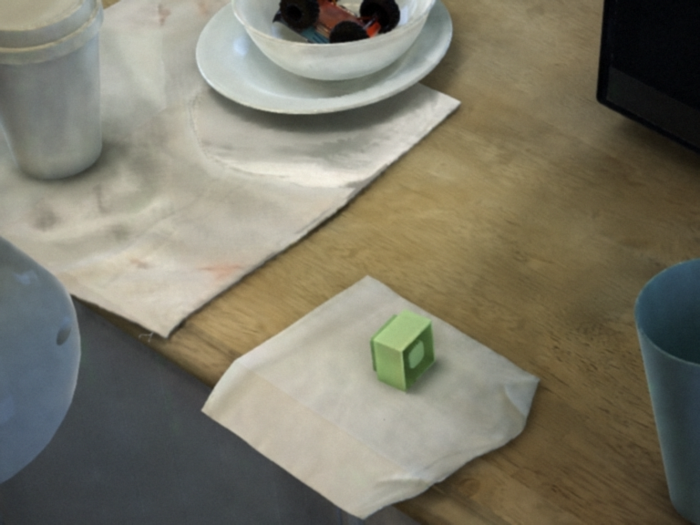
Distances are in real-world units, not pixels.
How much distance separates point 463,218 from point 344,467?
0.751ft

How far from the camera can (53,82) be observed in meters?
1.572

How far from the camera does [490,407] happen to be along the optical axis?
1421 millimetres

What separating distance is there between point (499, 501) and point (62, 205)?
39.1 cm

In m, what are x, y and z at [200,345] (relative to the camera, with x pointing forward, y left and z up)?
(1.495, 0.088, -0.049)

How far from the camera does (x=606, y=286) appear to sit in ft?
4.922

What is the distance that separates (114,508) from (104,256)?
0.280 m

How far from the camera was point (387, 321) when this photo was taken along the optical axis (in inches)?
56.85

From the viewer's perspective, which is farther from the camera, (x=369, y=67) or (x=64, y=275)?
(x=369, y=67)

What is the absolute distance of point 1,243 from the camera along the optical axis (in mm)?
977

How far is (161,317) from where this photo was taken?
4.962ft

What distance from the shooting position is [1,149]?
1.659 metres

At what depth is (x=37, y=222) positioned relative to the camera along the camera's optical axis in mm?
1593

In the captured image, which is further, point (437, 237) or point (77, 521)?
point (77, 521)

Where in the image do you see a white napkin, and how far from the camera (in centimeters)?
[313,412], 142.6 centimeters

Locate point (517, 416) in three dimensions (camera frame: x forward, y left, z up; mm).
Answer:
(1412, -93, -86)

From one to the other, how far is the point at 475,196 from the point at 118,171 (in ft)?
0.764

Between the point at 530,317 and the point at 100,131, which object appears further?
the point at 100,131
